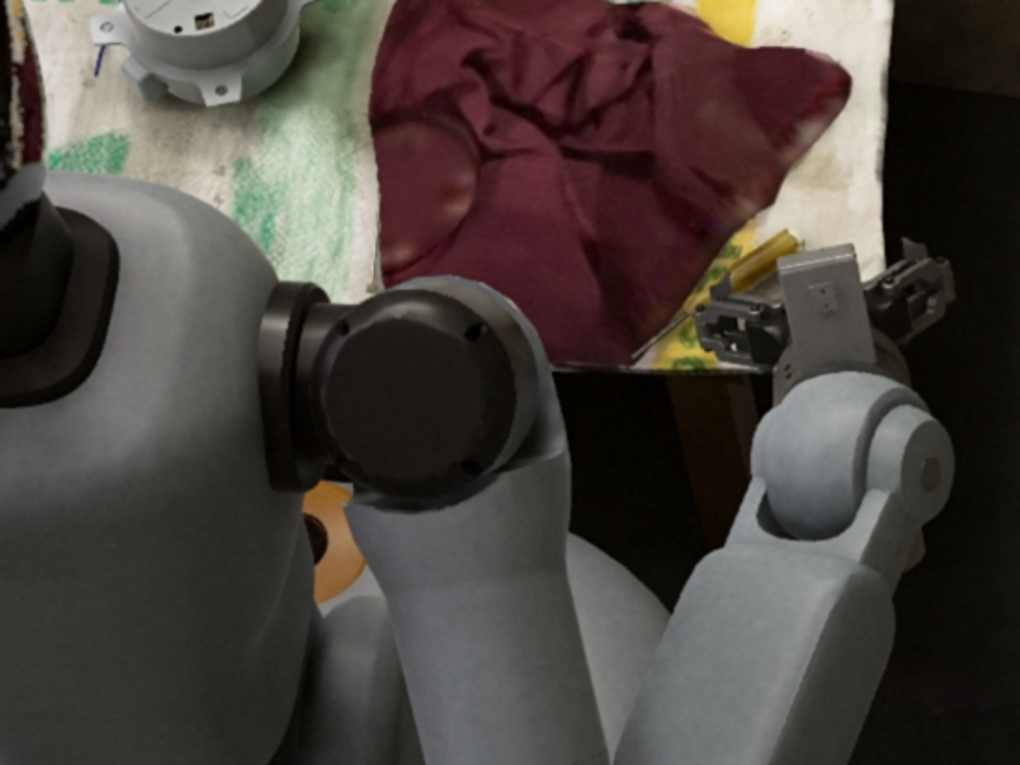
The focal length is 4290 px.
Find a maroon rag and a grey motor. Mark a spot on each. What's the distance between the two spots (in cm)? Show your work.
Maroon rag: at (500, 175), depth ≈ 263.3 cm
Grey motor: at (249, 25), depth ≈ 269.3 cm
Gap across the image ≈ 18.5 cm
Depth gap = 269.3 - 263.3 = 6.0 cm
Total distance = √(gap across the image² + depth gap²) = √(18.5² + 6.0²) = 19.4 cm
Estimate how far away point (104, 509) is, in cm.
199.4
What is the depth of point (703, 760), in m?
2.119
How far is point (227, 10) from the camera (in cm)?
268.9
